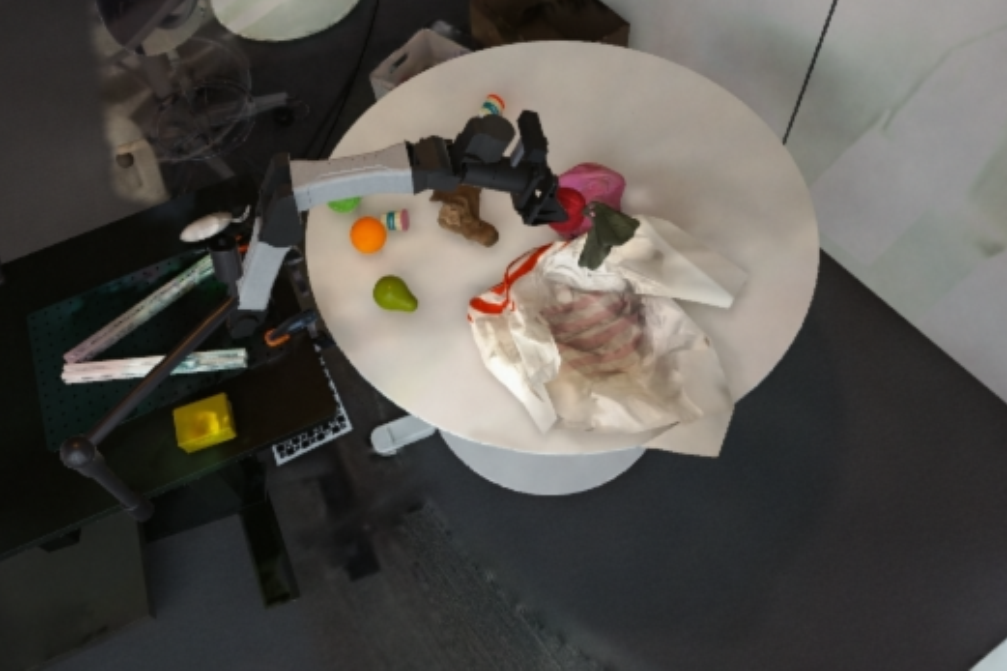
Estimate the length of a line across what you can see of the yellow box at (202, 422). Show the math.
True span ~ 9.9 cm
Endpoints: (176, 432), (232, 413)
Span in pixels = sqrt((232 - 176)**2 + (432 - 413)**2) = 59 px
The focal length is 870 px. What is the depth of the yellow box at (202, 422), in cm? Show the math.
Depth = focal length * true span / span in pixels = 870 * 9.9 / 59 = 146.0 cm
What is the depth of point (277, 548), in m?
2.184
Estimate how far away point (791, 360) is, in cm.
237.4
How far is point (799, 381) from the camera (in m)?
2.339
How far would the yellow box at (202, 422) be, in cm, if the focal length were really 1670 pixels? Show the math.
Depth = focal length * true span / span in pixels = 1670 * 9.9 / 59 = 280.2 cm
